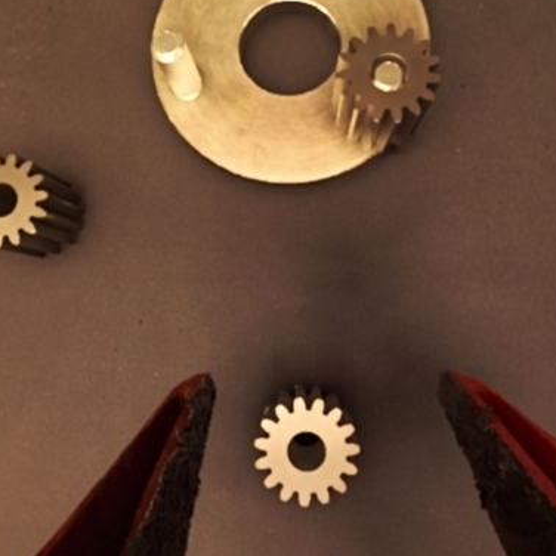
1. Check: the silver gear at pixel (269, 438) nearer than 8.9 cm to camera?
no
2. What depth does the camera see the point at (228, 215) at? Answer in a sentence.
The distance from the camera to the point at (228, 215) is 17.1 cm.
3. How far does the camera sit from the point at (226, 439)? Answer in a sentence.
In this image, the depth of the point at (226, 439) is roughly 15.9 cm.
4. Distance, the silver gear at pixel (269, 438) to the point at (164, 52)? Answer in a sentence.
Going straight from the silver gear at pixel (269, 438) to the point at (164, 52) covers 16.4 cm.
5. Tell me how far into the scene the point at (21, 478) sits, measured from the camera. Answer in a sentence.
From the viewpoint of this photo, the point at (21, 478) is 16.5 cm away.
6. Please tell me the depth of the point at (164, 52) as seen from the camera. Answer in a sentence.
The scene depth at the point at (164, 52) is 14.6 cm.
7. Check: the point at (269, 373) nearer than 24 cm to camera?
yes
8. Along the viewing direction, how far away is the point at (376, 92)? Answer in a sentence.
The range from the camera to the point at (376, 92) is 13.5 cm.
